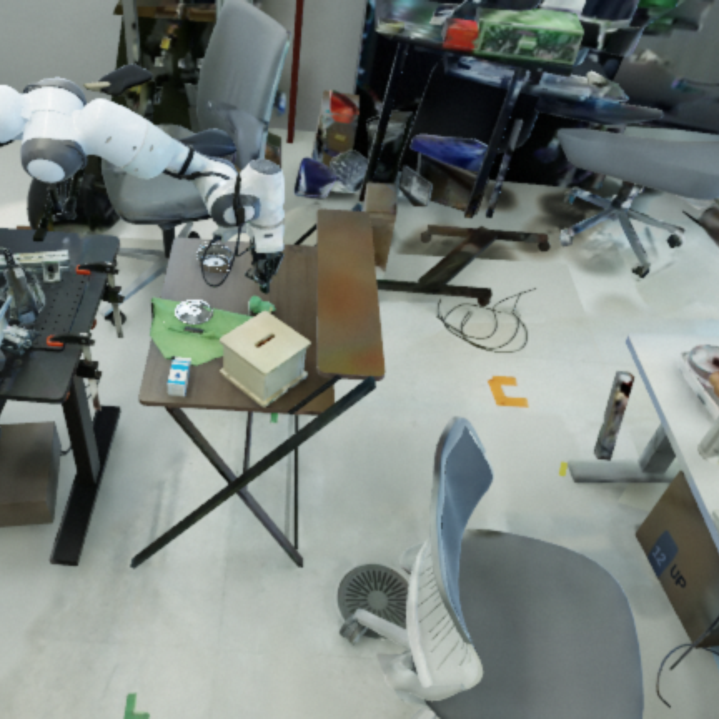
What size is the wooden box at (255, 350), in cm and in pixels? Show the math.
Real size: about 19.8 cm
Edge pixels: (231, 331), (297, 383)
Size in pixels = sqrt((297 - 231)^2 + (383 - 331)^2) = 84 px
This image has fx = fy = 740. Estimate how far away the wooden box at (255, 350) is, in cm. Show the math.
Distance from the camera = focal length * real size / size in pixels = 740 * 19.8 / 84 = 174.4 cm
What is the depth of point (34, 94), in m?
1.42
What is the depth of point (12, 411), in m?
2.55
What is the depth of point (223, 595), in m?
2.10
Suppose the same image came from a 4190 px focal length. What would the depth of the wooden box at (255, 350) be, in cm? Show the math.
Distance from the camera = focal length * real size / size in pixels = 4190 * 19.8 / 84 = 987.6 cm
